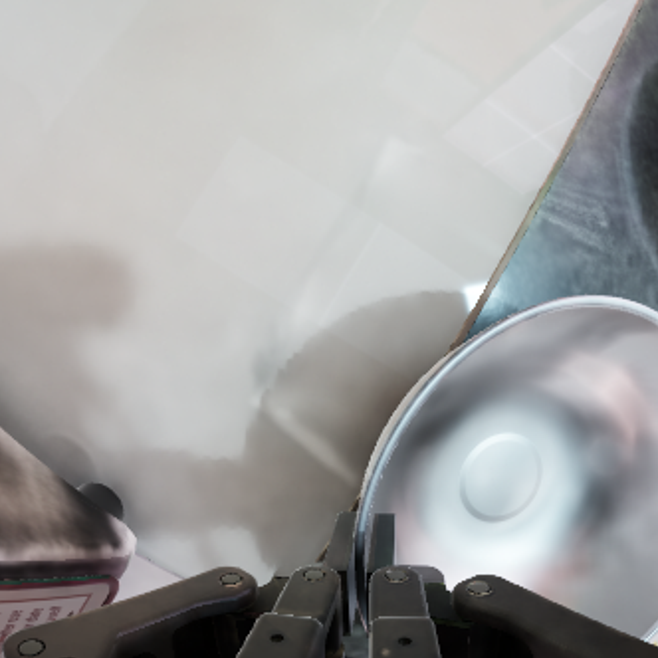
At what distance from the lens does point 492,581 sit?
0.328 feet

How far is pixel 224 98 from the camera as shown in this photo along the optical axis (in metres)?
0.190

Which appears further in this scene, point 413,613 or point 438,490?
point 438,490

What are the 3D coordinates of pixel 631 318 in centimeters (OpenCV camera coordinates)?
(10.0, -0.3, 15.1)

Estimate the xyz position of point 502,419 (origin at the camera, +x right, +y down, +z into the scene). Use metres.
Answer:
(0.071, 0.037, 0.201)

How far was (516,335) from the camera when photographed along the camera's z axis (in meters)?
0.178

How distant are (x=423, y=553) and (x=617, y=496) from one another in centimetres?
9.2

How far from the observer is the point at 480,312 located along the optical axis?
0.204m

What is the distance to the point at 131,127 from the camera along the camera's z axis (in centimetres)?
18.7

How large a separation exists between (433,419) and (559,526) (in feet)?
0.278

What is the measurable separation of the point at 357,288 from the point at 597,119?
13.9 centimetres

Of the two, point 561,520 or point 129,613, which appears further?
point 561,520

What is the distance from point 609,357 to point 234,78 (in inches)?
7.39

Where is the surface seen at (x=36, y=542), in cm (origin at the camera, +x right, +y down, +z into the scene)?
(-9.0, 6.5, 13.1)

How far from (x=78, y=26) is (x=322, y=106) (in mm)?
116

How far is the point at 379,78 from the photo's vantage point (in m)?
0.195

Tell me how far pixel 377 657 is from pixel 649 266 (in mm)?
217

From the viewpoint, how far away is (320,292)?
19.9 centimetres

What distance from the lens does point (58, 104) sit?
182 millimetres

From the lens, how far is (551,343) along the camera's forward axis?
0.607 feet
